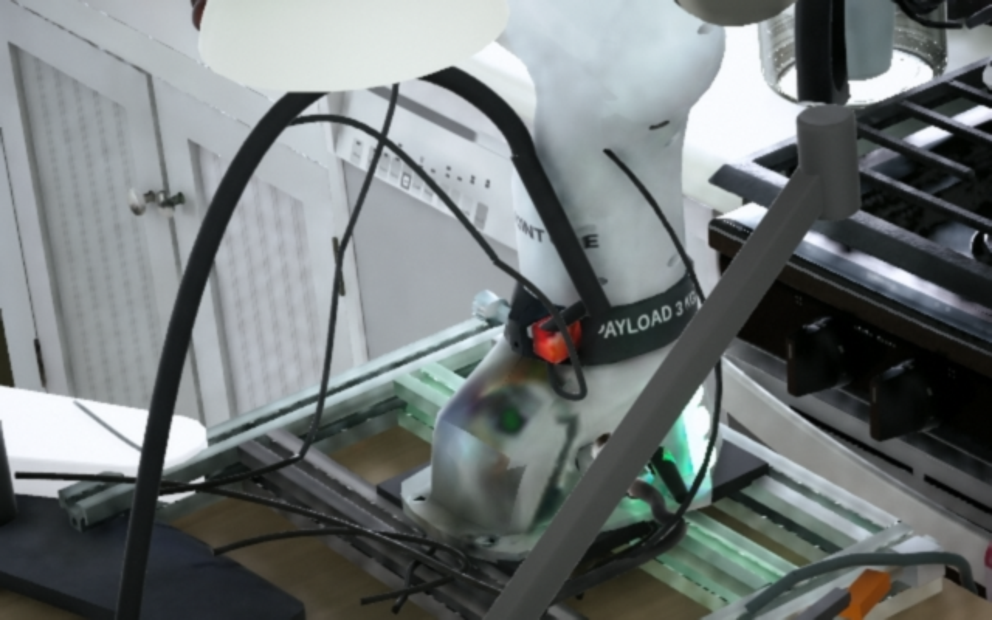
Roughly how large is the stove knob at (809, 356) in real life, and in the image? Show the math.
Actual size ≈ 5.1 cm
Edge pixels: (786, 362), (853, 346)
Size in pixels = √((853 - 786)² + (362 - 346)²) = 69 px
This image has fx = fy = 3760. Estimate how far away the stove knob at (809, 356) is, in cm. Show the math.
Depth = focal length × actual size / size in pixels = 3760 × 5.1 / 69 = 277.9 cm
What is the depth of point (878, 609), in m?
2.398
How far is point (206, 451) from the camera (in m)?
2.615
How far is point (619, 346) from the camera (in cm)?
243.8
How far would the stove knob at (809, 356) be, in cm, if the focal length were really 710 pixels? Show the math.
Depth = focal length × actual size / size in pixels = 710 × 5.1 / 69 = 52.5 cm
